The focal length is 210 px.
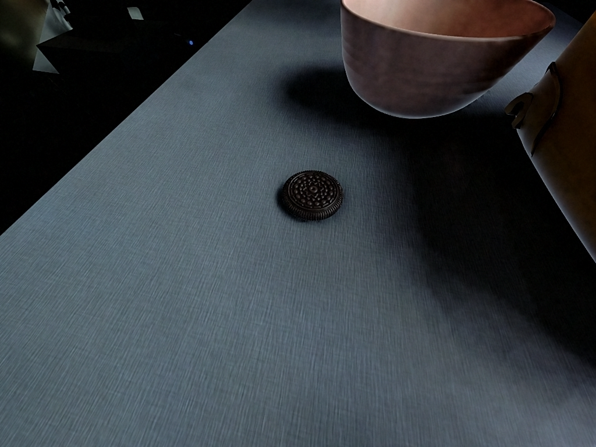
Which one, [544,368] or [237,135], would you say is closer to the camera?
[544,368]

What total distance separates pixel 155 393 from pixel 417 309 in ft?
0.44

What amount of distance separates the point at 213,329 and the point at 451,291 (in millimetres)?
132

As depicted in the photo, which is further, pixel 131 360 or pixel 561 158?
pixel 561 158

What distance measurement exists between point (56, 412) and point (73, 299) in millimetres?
51

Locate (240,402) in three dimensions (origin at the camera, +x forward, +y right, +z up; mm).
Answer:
(93, -25, -80)

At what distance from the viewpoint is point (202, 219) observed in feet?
0.48

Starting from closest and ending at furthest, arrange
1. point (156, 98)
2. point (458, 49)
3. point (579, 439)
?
1. point (579, 439)
2. point (458, 49)
3. point (156, 98)

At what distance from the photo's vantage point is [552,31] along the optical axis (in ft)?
1.13

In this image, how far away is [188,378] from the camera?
0.322 ft

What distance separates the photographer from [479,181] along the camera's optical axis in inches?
6.49

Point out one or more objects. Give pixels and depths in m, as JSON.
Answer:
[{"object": "dark round cookie", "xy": [309, 192], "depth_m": 0.147}]

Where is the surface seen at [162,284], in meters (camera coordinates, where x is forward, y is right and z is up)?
(0.122, -0.079, -0.035)

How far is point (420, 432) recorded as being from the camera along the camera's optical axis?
8.8 centimetres

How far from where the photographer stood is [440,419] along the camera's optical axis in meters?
0.09

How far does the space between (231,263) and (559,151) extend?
0.22 metres

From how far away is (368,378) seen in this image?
9.8cm

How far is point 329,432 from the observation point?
8.8 centimetres
